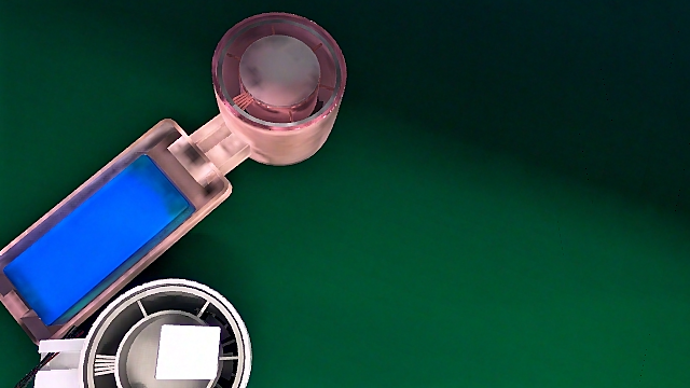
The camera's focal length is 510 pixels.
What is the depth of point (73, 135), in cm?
26.5
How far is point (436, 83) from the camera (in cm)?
30.6
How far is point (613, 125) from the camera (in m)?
0.315
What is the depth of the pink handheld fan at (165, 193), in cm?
23.4
